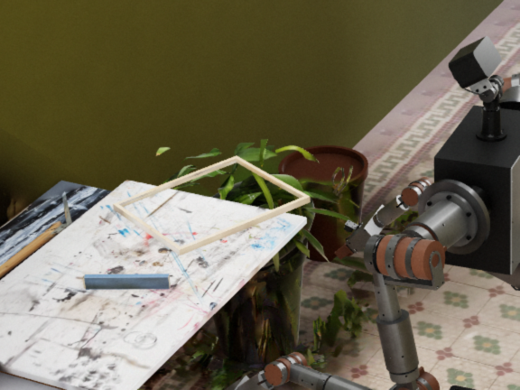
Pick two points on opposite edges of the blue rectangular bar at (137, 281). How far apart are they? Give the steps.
Real size: about 22.5 cm
Edge pixels: (83, 281), (169, 281)
Size in the image = 169 - 83 = 86 px
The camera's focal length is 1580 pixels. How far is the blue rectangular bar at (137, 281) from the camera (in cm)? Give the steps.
Depth = focal length * real size / size in the image = 1580 * 22.5 / 86 = 413.4 cm
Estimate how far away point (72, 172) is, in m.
4.722
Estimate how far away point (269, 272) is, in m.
4.930
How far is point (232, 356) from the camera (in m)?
5.175
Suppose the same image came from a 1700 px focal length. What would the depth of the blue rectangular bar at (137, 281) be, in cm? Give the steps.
Depth = focal length * real size / size in the image = 1700 * 22.5 / 86 = 444.8 cm
